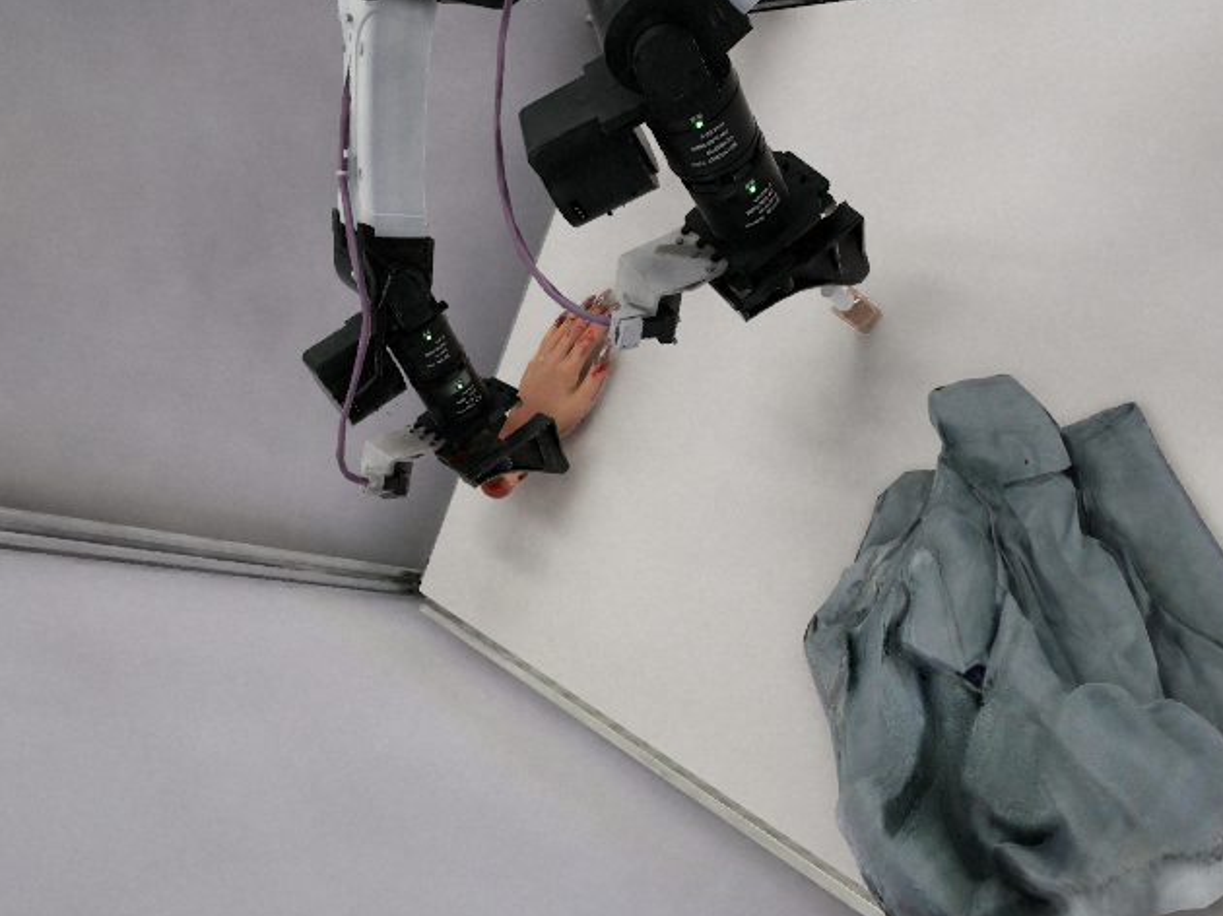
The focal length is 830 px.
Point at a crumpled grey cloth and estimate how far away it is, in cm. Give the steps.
Position in the image: (1020, 678)
Endpoints: (900, 477), (1165, 913)
Span in pixels = sqrt((1165 - 900)^2 + (913 - 477)^2) = 510 px
Physical span: about 31.0 cm
Distance = focal length * physical span / span in pixels = 830 * 31.0 / 510 = 50.5 cm
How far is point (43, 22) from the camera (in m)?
0.681
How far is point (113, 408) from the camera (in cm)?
78.1
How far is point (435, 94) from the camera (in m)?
0.935
